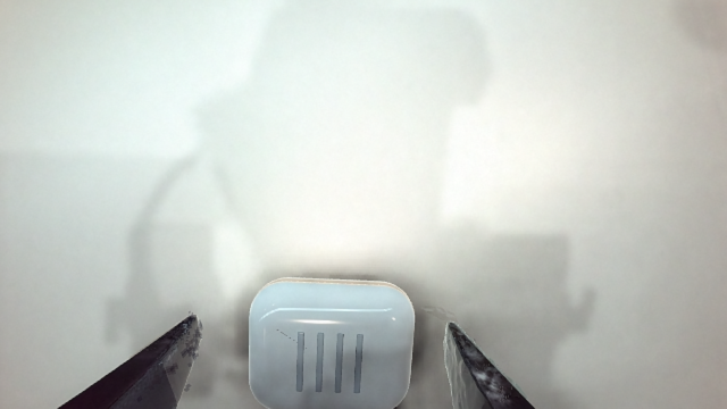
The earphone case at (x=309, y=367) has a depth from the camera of 0.093 m.
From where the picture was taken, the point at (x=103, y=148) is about 0.105 m away.
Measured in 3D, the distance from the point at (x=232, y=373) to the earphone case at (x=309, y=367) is 0.043 m.
